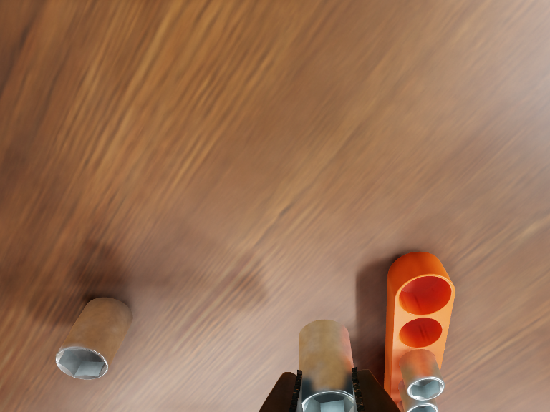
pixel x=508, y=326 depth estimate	5.5 inches.
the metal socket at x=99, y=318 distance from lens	5.1 inches.
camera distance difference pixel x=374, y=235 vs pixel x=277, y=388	1.5 inches.
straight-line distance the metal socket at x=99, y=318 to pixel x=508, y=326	5.6 inches.
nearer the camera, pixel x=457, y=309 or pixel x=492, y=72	Pixel x=492, y=72.
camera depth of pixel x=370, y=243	4.8 inches.
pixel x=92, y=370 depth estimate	5.1 inches.
